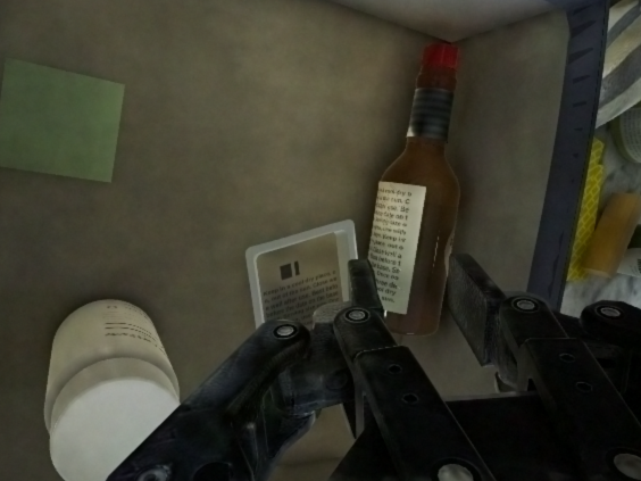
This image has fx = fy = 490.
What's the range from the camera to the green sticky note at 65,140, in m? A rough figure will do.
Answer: Approximately 0.24 m.
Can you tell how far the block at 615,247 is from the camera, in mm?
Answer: The block at 615,247 sits about 413 mm away.
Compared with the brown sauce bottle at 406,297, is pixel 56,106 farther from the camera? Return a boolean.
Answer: false
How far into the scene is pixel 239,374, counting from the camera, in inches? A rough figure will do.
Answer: That's 4 in.
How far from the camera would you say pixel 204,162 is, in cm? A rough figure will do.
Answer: 27 cm.
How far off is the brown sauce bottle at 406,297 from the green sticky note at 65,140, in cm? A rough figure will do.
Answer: About 20 cm.
